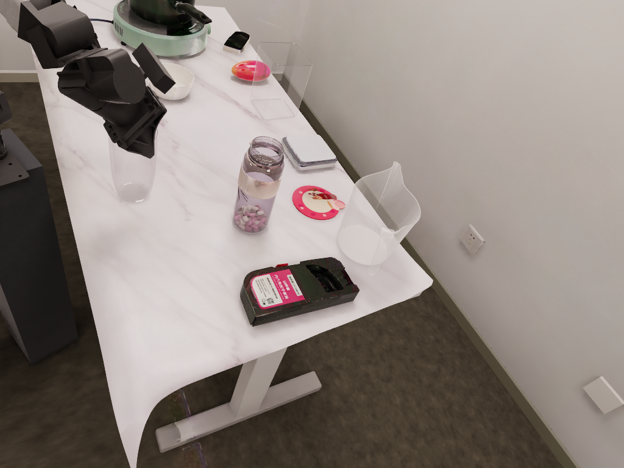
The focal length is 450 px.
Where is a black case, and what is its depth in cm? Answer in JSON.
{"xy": [258, 295], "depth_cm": 79.7}
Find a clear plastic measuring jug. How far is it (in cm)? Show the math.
Pixel: (363, 239)
Edge pixels: (344, 253), (403, 181)
Apparent size = √((403 - 344)² + (253 - 181)²) = 93 px
Physical size ≈ 20.2 cm
Distance from the camera = focal length × physical size / apparent size = 450 × 20.2 / 93 = 97.7 cm
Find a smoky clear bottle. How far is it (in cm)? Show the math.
Pixel: (254, 213)
Edge pixels: (246, 232), (270, 137)
Apparent size = √((270 - 246)² + (232 - 137)²) = 98 px
Physical size ≈ 20.5 cm
Distance from the camera = focal length × physical size / apparent size = 450 × 20.5 / 98 = 94.1 cm
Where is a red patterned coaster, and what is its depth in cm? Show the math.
Pixel: (325, 206)
Edge pixels: (293, 192), (337, 213)
Apparent size = √((337 - 293)² + (213 - 192)²) = 49 px
Physical size ≈ 11.6 cm
Distance from the camera = focal length × physical size / apparent size = 450 × 11.6 / 49 = 106.5 cm
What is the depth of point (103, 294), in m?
0.772
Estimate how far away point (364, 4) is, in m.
2.064
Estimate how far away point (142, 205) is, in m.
0.913
